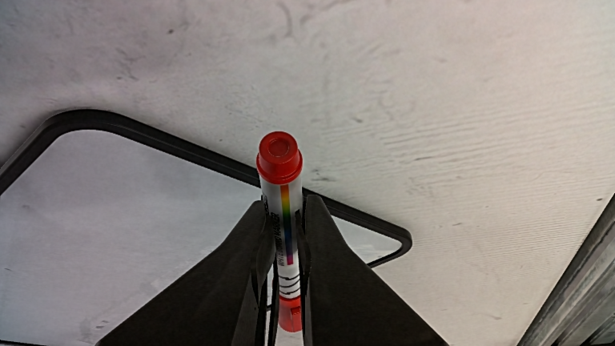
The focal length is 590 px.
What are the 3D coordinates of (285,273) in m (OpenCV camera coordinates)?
(-0.007, 0.030, 0.174)

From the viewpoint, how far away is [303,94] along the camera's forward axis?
0.726ft

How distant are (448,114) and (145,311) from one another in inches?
6.86

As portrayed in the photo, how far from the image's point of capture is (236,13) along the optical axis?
18.4cm

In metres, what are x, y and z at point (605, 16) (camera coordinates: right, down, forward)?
(0.100, -0.053, 0.198)

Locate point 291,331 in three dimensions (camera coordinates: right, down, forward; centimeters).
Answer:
(-0.6, 6.1, 22.9)

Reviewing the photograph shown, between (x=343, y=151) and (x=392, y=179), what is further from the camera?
(x=392, y=179)

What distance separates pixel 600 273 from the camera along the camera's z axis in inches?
15.40

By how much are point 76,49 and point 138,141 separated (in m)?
0.046

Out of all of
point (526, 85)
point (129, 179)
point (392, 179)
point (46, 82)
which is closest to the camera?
point (46, 82)

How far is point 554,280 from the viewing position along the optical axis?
43.4 cm

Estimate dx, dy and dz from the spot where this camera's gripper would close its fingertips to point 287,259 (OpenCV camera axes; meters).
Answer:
(0.000, 0.011, 0.006)

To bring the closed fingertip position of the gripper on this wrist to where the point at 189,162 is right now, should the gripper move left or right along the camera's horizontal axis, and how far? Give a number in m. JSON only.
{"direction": "left", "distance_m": 0.043}

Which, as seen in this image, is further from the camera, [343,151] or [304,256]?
[343,151]

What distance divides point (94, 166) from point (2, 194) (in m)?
0.046

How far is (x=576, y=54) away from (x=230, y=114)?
5.12 inches

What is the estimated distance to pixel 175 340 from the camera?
8.5 cm

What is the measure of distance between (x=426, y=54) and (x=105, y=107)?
4.68 inches

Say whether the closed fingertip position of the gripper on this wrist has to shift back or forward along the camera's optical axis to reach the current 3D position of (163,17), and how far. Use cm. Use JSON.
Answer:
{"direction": "forward", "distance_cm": 2.5}

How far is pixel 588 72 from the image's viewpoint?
0.224 m

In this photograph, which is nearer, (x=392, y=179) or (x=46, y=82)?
(x=46, y=82)

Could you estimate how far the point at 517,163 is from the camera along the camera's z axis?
28.0 centimetres

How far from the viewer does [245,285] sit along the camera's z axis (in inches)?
4.06

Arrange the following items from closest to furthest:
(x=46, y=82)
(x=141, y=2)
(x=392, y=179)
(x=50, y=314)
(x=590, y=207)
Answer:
(x=141, y=2), (x=46, y=82), (x=392, y=179), (x=590, y=207), (x=50, y=314)

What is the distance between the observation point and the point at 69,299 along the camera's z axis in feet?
1.225

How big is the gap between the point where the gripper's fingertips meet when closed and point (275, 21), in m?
0.069

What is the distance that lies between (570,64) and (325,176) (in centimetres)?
11.4
